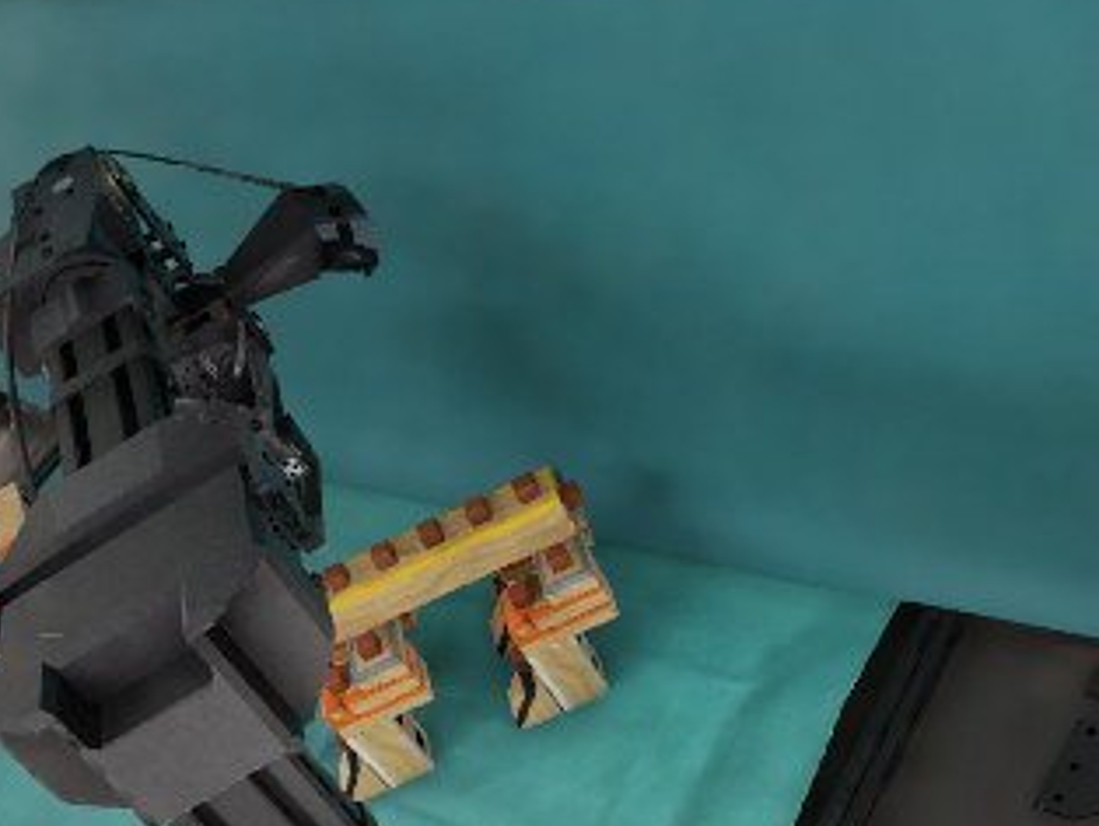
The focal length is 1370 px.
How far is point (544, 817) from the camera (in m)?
0.85
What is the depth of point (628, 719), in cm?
86.9
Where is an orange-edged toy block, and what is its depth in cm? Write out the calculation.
Pixel: (530, 617)
Opposite edges: (507, 625), (608, 584)
Apparent size = √((608 - 507)² + (625 - 584)²) = 109 px
True size ≈ 6.6 cm
Depth = focal length × true size / apparent size = 1370 × 6.6 / 109 = 83.0 cm
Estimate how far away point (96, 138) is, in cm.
94.2
